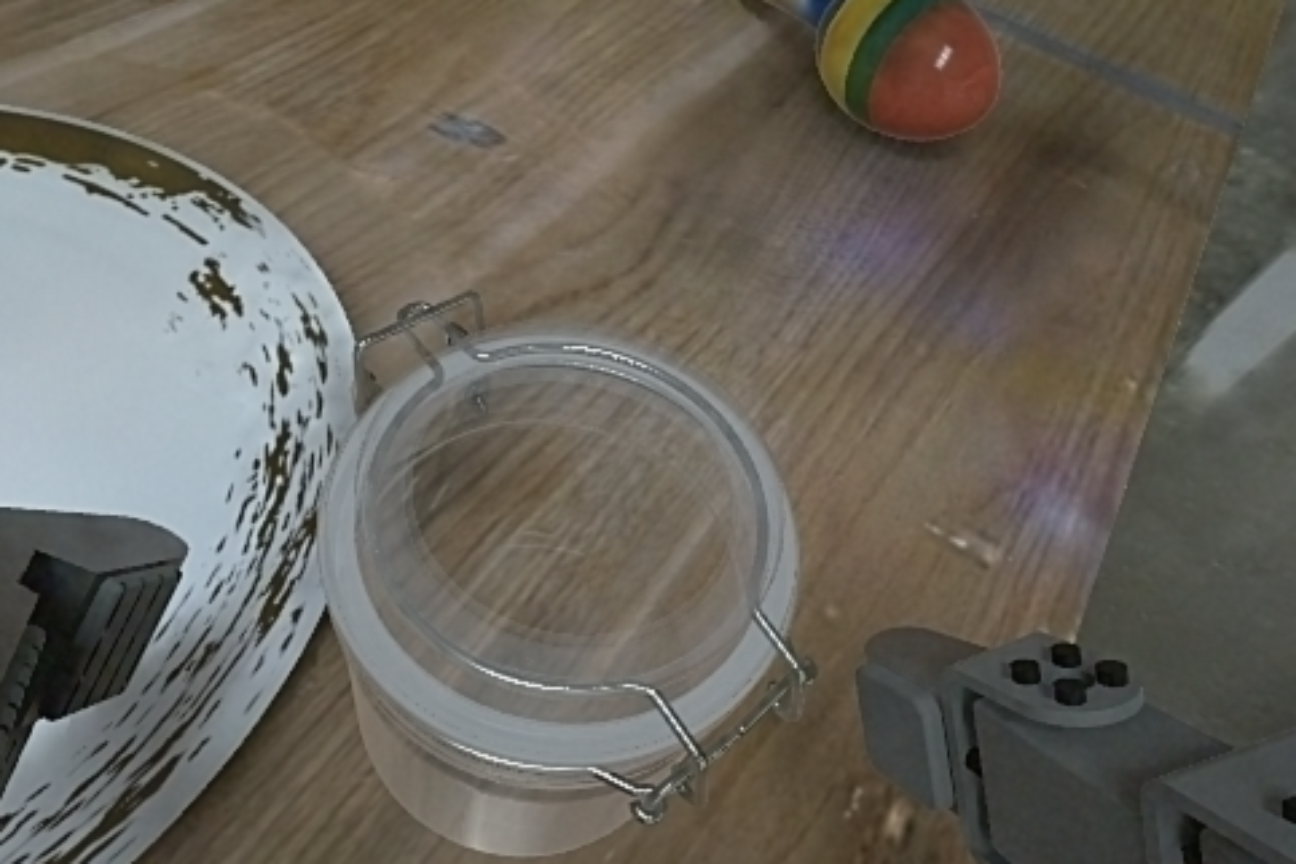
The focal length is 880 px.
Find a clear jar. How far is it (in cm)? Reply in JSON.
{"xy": [613, 478], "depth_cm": 13.9}
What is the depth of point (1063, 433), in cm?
28.7
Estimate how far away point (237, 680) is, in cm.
18.5
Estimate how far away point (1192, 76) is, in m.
0.45
